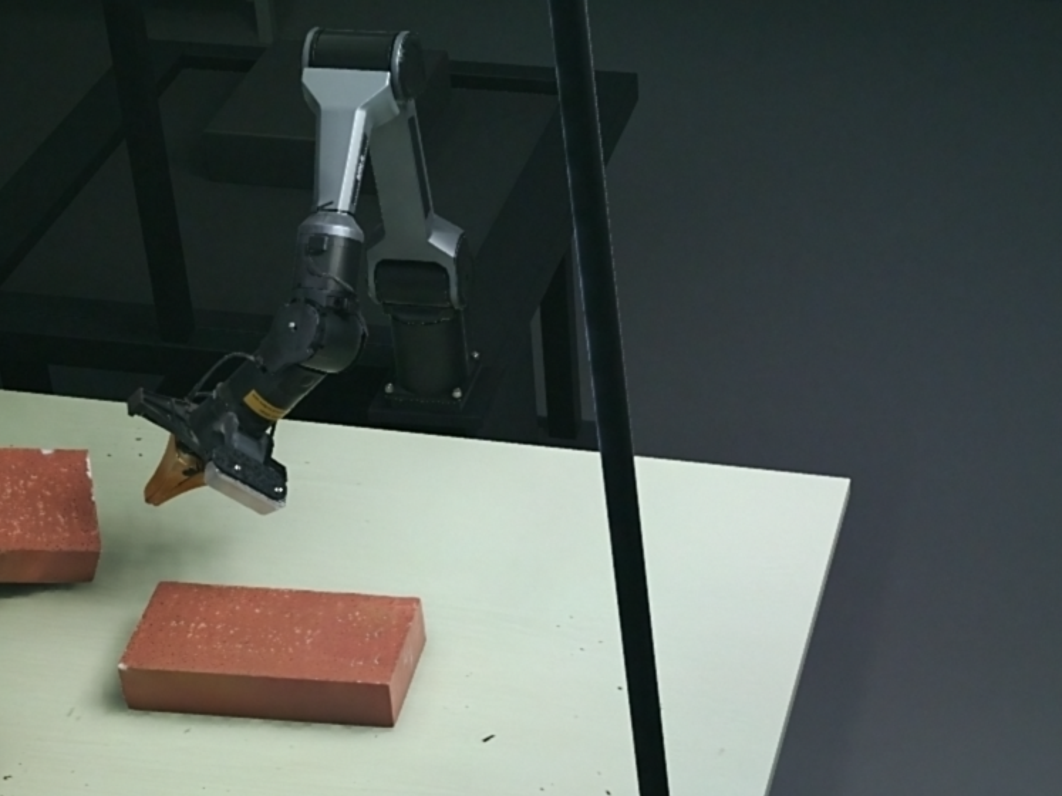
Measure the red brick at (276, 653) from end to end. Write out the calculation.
Physical size ≈ 24.9 cm
Endpoints: (128, 643), (417, 663)
Apparent size = √((417 - 128)² + (663 - 643)²) = 290 px
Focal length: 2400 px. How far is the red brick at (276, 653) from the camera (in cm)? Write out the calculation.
Depth = focal length · physical size / apparent size = 2400 · 24.9 / 290 = 206.1 cm
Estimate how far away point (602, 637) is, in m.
2.134
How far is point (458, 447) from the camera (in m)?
2.384
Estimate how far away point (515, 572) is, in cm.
221.5
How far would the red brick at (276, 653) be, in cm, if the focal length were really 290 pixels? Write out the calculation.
Depth = focal length · physical size / apparent size = 290 · 24.9 / 290 = 24.9 cm
